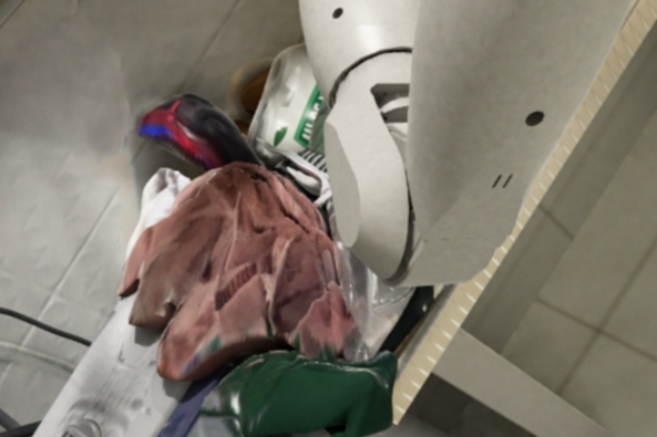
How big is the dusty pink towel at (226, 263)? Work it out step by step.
Actual size ≈ 22.8 cm
Opposite edges: (213, 169), (240, 356)
Size in pixels = √((240 - 213)² + (356 - 169)²) = 189 px
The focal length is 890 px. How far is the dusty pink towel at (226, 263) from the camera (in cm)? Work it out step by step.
Distance = focal length · actual size / size in pixels = 890 · 22.8 / 189 = 107.4 cm
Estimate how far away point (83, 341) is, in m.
1.301
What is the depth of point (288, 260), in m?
1.006
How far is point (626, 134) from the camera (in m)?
1.929
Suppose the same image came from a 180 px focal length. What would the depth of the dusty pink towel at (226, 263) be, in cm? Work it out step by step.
Distance = focal length · actual size / size in pixels = 180 · 22.8 / 189 = 21.7 cm
